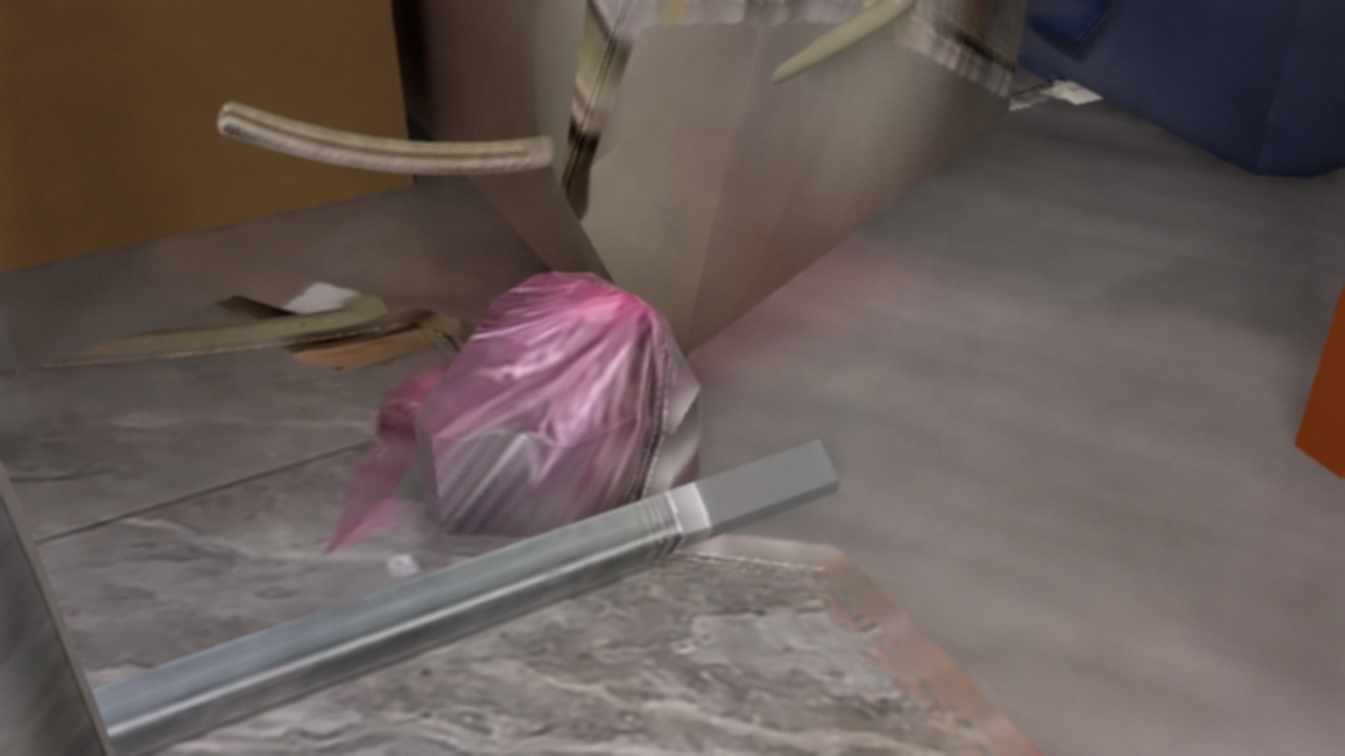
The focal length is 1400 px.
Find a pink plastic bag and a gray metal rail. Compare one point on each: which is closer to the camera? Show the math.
Pink plastic bag: pixel (615, 385), depth ≈ 70.2 cm
Gray metal rail: pixel (303, 657), depth ≈ 63.8 cm
Depths: 63.8 < 70.2
Closer to the camera: gray metal rail
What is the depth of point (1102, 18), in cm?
114.7
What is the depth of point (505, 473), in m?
0.705
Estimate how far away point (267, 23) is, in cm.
94.0
